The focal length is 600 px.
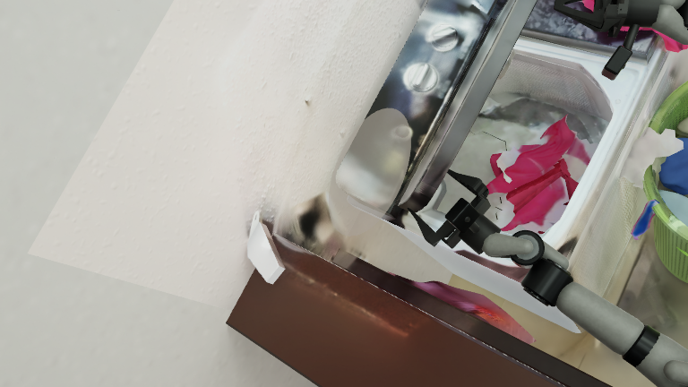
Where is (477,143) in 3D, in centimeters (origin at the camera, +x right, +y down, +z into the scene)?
(32.3, -12.0, 144.1)

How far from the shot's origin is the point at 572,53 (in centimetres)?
114.8

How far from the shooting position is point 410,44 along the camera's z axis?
3.972 feet

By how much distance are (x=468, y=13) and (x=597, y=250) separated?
60.0 cm

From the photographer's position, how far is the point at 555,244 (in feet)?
3.427

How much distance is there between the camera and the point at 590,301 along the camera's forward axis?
91.5 cm

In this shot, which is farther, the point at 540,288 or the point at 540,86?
the point at 540,86

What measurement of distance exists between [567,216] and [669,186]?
42.3 centimetres

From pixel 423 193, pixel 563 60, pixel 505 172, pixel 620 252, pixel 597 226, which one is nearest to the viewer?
pixel 423 193

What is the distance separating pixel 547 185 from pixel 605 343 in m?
0.405

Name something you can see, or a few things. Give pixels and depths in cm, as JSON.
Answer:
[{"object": "flat block", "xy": [265, 252], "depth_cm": 105.8}, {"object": "pale garment", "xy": [649, 142], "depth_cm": 123.9}]

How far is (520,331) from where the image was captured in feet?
3.920

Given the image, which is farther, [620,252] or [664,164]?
[620,252]

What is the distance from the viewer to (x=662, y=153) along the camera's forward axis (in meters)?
1.247

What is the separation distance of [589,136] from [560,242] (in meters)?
0.398

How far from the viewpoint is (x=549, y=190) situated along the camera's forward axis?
4.012 ft

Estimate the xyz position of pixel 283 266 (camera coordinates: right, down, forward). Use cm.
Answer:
(-10.7, 12.9, 105.5)

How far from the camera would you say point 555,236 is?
1.049 m
